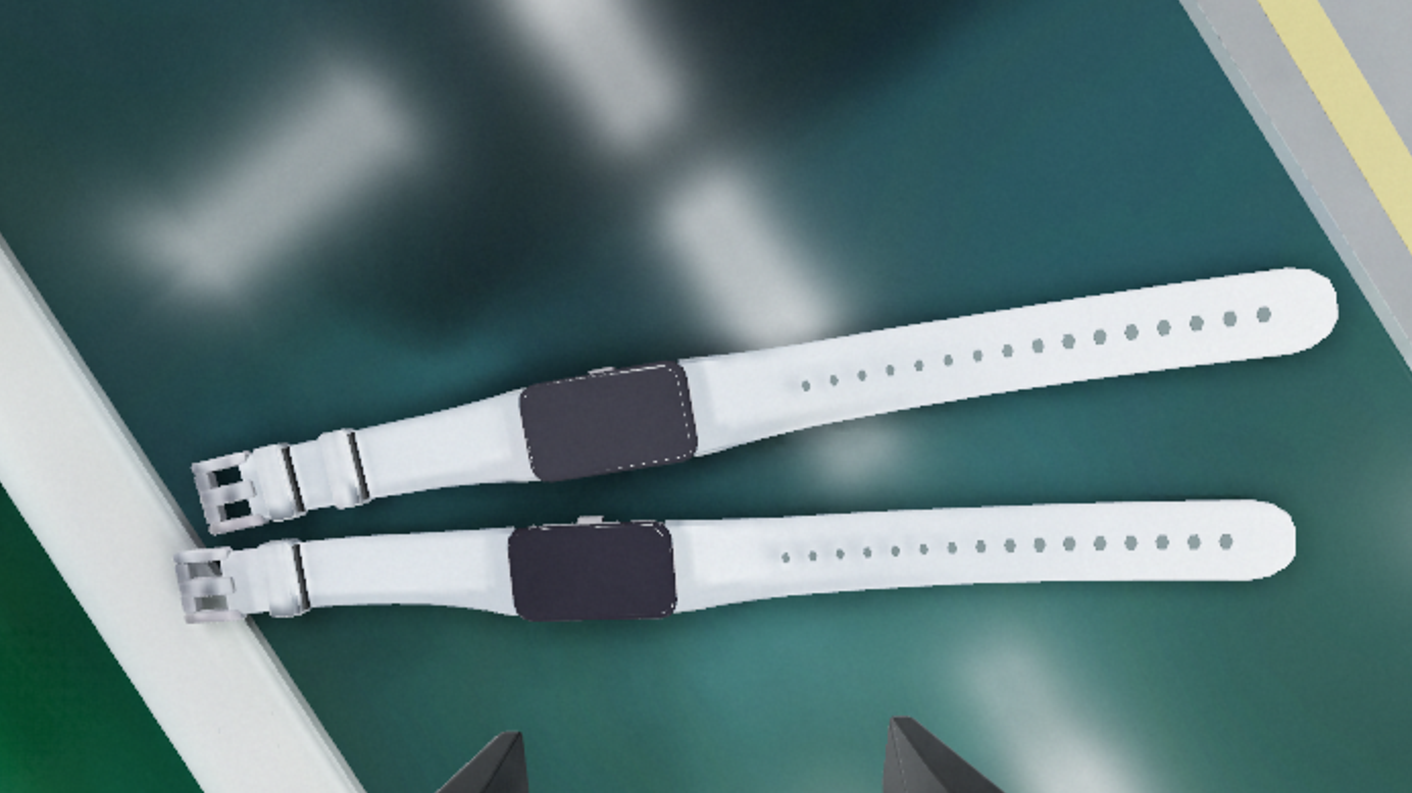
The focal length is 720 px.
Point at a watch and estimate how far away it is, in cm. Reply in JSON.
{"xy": [890, 359], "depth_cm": 16.2}
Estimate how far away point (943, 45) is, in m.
0.157
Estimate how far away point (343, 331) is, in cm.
18.9
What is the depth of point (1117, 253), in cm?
15.6
